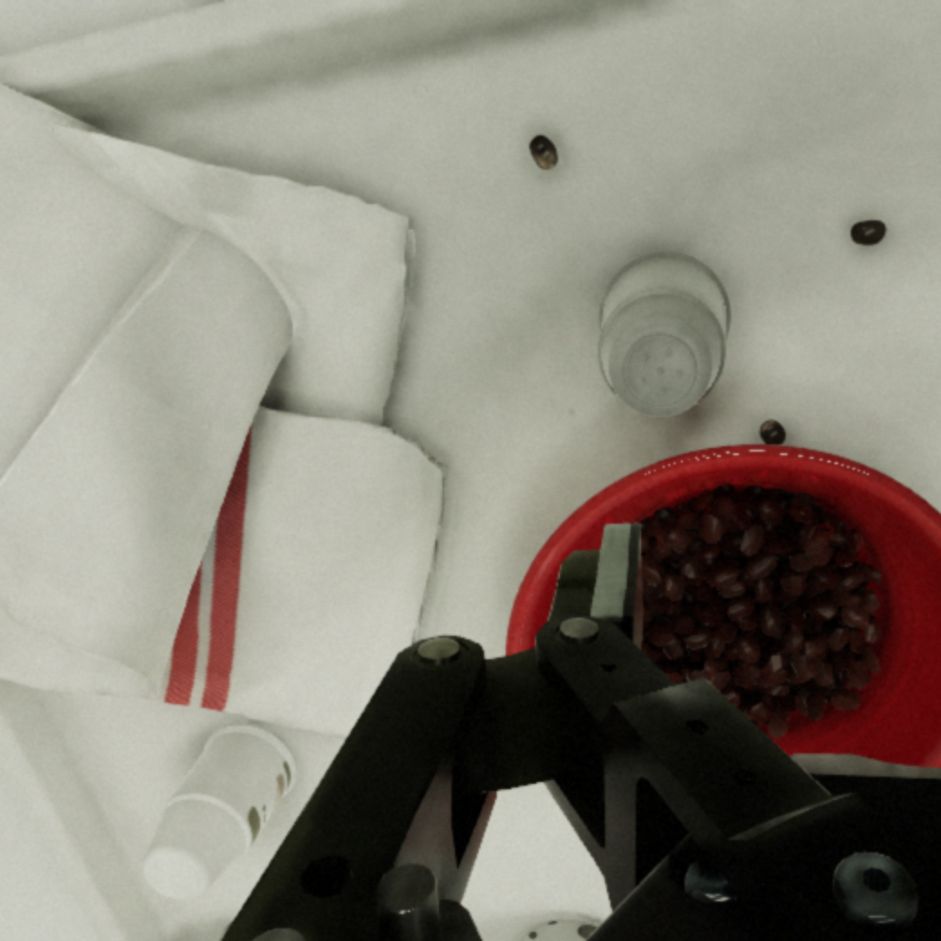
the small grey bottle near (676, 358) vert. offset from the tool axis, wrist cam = Up: 2 cm
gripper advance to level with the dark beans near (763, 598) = 14 cm
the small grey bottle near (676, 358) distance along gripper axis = 8 cm
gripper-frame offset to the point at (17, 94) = Left: 23 cm / up: 9 cm / forward: 13 cm
